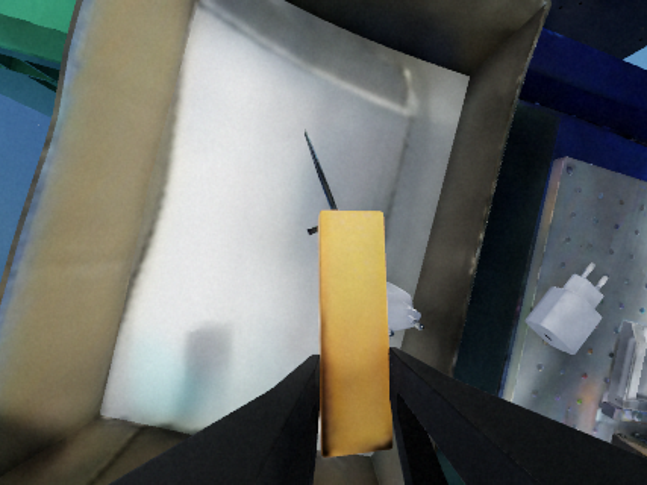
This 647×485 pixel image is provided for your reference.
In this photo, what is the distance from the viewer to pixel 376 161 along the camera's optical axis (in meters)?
0.223

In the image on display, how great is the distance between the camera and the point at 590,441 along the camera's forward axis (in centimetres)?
2.9

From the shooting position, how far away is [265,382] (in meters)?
0.211

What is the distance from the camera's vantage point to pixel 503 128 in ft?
0.550

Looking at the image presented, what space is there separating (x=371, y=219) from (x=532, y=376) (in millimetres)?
266

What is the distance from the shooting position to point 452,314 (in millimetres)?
172

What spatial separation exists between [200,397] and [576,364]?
1.116 feet

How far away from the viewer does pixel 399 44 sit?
0.217m

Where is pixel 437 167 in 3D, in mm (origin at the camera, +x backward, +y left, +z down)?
(-227, -104, -68)

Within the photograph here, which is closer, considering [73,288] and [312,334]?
[73,288]

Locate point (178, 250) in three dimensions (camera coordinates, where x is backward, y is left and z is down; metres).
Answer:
(-0.197, 0.105, 0.006)

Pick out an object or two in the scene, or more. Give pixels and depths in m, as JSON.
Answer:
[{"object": "orange block", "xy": [362, 349], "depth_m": 0.085}, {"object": "white charger plug", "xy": [565, 316], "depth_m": 0.202}]

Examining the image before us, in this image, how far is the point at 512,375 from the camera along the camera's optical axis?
235 mm

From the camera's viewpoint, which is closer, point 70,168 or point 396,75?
point 70,168

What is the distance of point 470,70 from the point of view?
0.221 m

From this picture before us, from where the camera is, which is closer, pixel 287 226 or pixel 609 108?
pixel 287 226

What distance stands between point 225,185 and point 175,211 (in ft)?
0.128

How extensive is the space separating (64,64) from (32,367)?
0.153 metres
